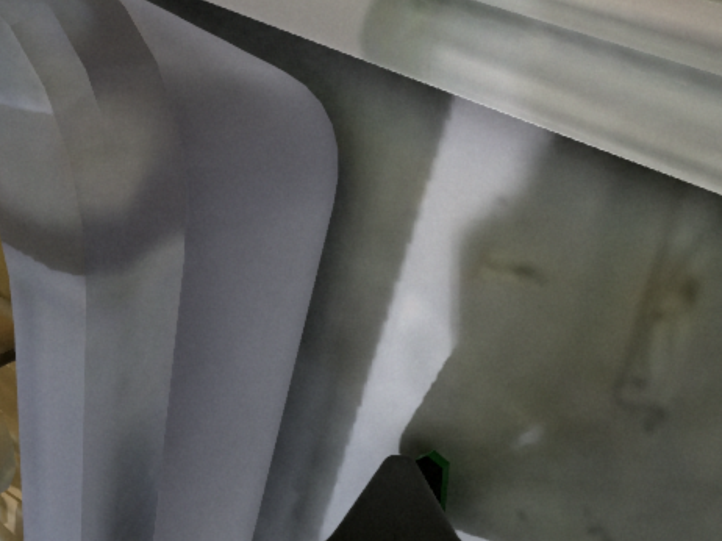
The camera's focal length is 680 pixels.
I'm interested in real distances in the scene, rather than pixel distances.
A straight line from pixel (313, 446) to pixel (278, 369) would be 23 millimetres long.
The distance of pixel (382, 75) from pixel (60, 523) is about 66 millimetres.
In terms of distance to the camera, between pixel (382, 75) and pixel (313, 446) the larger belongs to pixel (313, 446).
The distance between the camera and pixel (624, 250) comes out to 81 millimetres.
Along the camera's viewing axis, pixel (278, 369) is 112 millimetres out.
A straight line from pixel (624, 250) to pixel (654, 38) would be 27 millimetres long.
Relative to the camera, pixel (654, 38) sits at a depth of 63 millimetres.
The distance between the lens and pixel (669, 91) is 63 millimetres.
